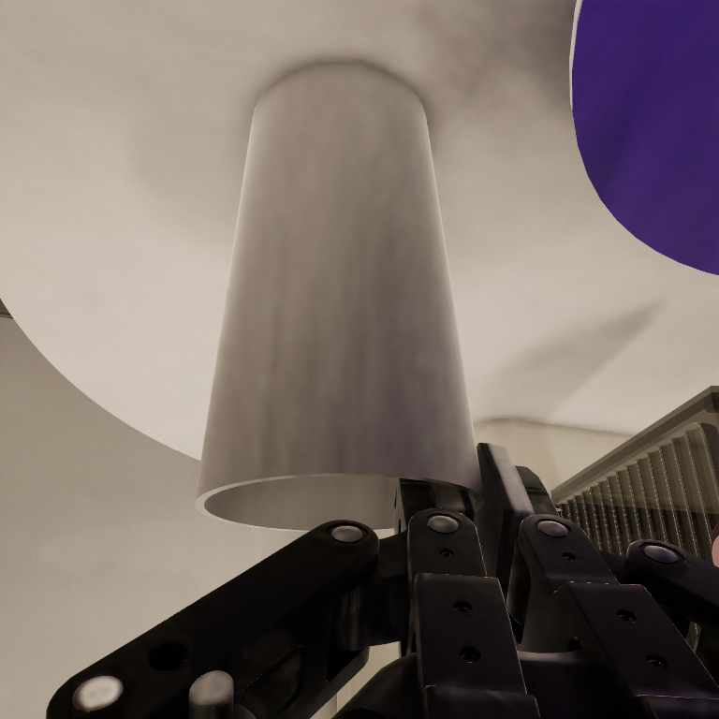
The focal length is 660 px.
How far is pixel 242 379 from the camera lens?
0.459 ft

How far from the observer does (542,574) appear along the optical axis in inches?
4.32

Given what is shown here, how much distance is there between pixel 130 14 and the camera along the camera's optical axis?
162mm

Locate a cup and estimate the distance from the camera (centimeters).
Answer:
[344,392], 13.1 centimeters

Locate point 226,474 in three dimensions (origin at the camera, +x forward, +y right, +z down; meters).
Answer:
(0.132, -0.027, 0.023)

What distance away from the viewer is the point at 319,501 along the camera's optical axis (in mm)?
184

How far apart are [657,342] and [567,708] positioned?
0.951 feet

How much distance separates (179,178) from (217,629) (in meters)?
0.165

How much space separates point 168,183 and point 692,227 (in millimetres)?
159

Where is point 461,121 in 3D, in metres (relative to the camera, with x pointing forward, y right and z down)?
(0.196, 0.030, -0.071)

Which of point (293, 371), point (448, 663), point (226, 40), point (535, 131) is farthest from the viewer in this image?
point (535, 131)

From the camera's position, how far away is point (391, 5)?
0.161m

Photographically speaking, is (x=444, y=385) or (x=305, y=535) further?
(x=444, y=385)

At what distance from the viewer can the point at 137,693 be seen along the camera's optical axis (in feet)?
0.260

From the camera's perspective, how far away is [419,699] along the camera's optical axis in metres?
0.080

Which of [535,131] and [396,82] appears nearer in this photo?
[396,82]

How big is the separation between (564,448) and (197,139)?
33.8 cm

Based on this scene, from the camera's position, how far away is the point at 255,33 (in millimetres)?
168
